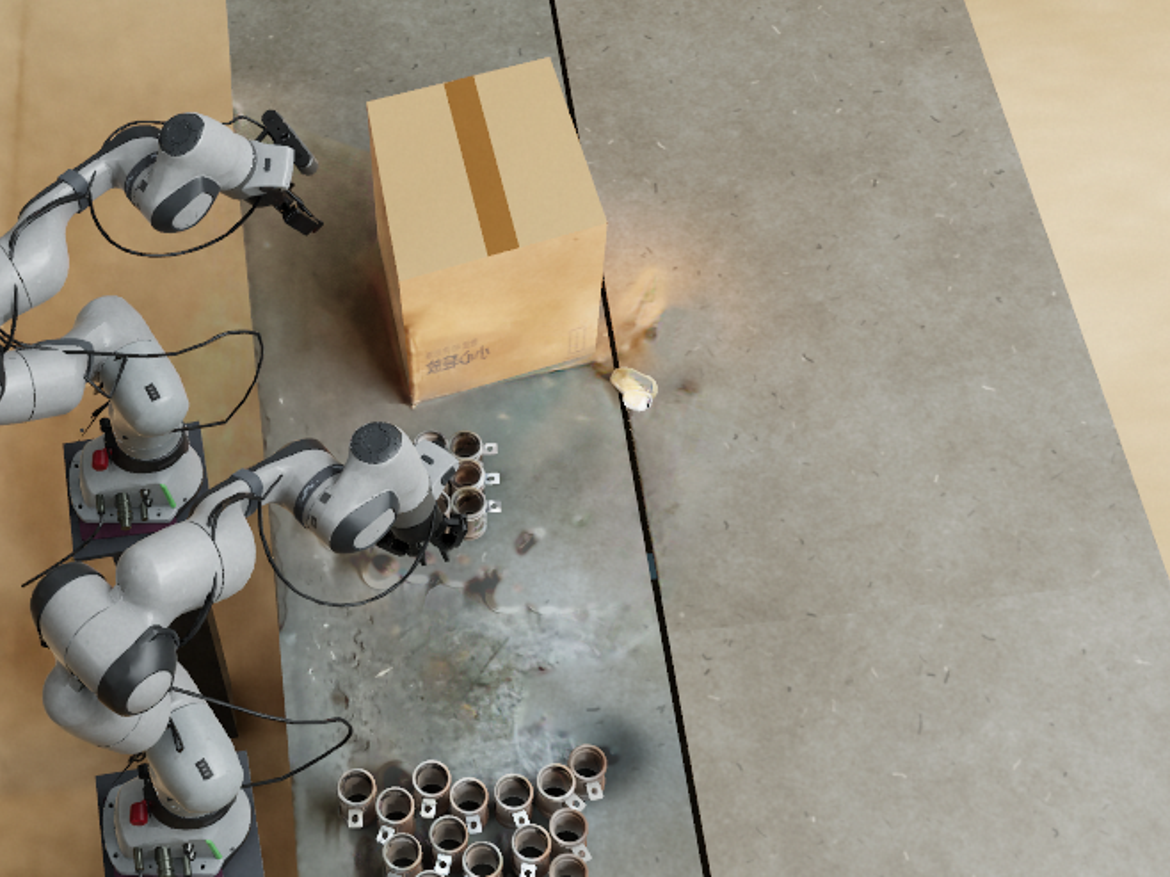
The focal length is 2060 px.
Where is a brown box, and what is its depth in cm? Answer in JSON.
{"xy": [491, 242], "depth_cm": 322.3}
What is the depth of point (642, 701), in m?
3.189
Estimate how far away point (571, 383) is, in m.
3.513
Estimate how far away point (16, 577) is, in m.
4.444
